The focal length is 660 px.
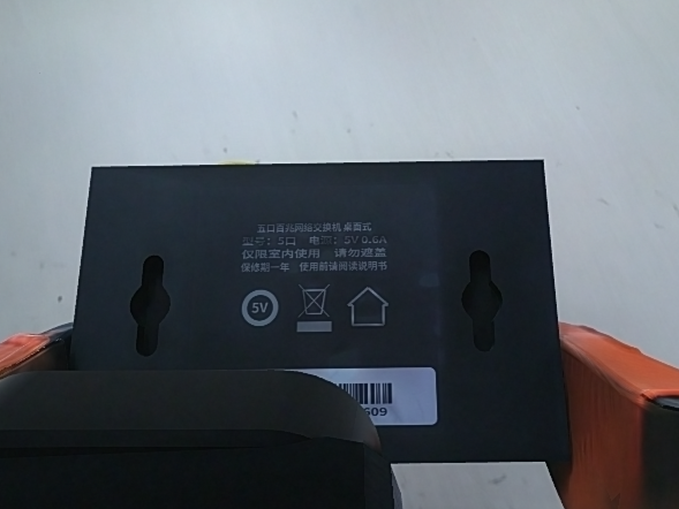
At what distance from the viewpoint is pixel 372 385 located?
10.8 centimetres

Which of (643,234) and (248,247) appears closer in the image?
(248,247)

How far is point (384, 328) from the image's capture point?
11.0cm

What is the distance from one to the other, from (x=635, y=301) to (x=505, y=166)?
0.123 metres

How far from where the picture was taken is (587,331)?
11.7 centimetres

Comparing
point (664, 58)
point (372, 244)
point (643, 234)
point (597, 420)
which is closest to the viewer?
point (597, 420)

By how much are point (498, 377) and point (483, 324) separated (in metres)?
0.010

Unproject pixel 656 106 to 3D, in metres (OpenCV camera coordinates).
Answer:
(0.120, -0.056, 0.241)

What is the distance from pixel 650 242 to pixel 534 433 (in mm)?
143

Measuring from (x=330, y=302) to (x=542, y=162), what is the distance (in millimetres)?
46

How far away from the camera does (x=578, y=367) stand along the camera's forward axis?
10.0 centimetres

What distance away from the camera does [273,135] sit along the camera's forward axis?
0.802ft

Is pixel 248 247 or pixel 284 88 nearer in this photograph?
pixel 248 247

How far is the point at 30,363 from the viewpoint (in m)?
0.102

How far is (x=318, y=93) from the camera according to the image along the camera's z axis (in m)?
0.250

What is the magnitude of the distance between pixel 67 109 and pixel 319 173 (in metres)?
0.172

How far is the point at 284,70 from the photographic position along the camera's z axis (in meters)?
0.255

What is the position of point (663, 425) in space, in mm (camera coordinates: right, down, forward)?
(35, 19, 70)

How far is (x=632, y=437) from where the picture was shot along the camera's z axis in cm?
7.9

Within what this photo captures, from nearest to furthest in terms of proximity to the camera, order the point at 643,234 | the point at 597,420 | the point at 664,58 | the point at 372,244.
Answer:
the point at 597,420 < the point at 372,244 < the point at 643,234 < the point at 664,58

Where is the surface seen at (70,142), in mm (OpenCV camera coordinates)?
(-99, -42, 248)

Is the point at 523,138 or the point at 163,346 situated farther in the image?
the point at 523,138

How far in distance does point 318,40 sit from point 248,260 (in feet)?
0.552
